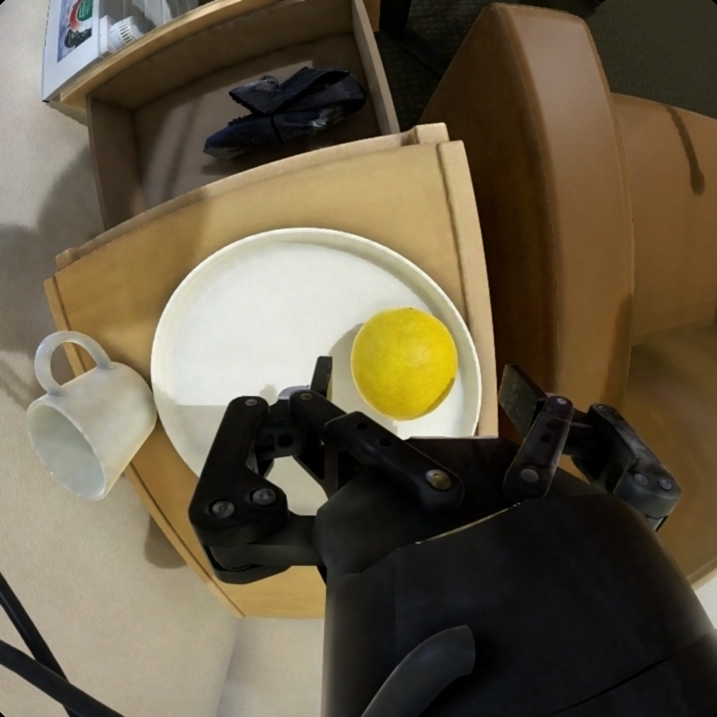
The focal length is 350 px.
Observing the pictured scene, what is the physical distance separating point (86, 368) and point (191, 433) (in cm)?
13.6

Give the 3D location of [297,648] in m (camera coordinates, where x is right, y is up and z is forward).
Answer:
(-0.121, -0.573, 0.510)

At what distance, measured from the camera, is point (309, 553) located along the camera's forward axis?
2.83 inches

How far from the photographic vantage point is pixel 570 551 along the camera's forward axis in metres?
0.034

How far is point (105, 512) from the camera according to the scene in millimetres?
358

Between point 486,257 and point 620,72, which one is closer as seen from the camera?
point 486,257

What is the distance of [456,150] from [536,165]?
0.317 feet

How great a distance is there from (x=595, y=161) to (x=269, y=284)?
0.986ft

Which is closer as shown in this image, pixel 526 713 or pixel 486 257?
pixel 526 713

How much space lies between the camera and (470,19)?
0.640 meters

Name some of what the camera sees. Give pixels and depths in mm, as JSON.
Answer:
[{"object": "white mug", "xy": [93, 432], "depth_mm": 186}, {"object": "yellow lemon", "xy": [402, 374], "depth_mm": 186}, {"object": "crumpled dark cloth", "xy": [331, 95], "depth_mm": 271}]

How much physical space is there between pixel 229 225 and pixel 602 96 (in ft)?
1.149

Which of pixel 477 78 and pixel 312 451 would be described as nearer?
pixel 312 451

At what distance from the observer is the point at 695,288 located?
0.468 meters

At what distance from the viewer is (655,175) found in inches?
15.60

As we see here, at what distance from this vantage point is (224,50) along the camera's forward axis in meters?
0.269

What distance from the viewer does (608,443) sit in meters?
0.111

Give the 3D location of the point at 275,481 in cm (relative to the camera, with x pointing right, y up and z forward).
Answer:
(-7.6, -11.3, 30.1)
